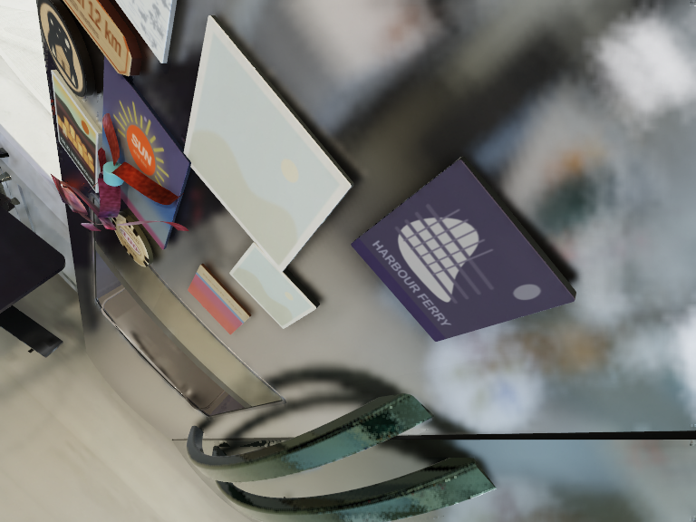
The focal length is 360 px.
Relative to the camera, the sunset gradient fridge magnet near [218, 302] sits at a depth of 0.32 metres.
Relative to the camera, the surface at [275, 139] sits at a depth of 0.17 metres.
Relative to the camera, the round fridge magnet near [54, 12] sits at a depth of 0.23 metres.
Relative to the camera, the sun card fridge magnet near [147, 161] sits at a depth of 0.26 metres.
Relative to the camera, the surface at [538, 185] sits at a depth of 0.12 metres.
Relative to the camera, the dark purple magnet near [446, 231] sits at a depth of 0.15 metres.
